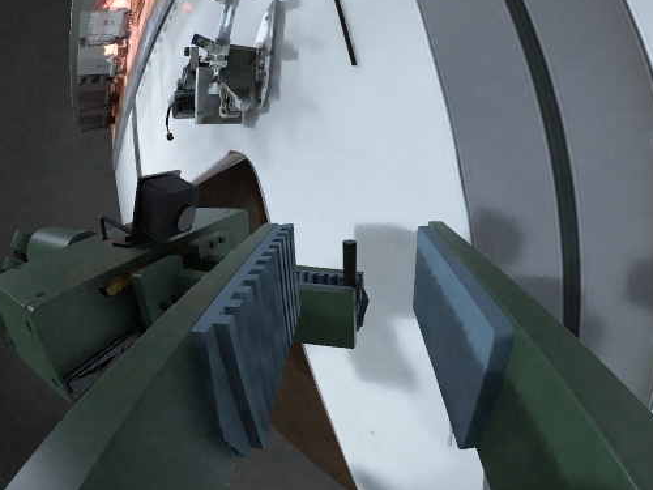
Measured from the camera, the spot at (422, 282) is 7cm away.
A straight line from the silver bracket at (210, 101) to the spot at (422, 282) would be 36cm long.
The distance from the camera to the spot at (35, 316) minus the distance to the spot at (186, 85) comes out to -33cm.
